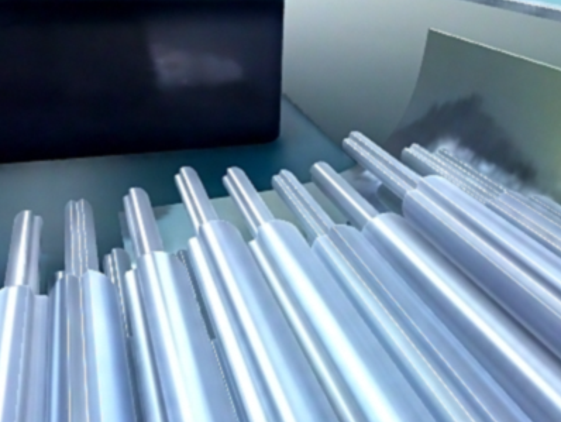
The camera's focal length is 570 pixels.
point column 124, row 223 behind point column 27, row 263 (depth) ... 0.053 m
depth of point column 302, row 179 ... 0.207 m
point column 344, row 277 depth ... 0.105 m
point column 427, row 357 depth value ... 0.083 m
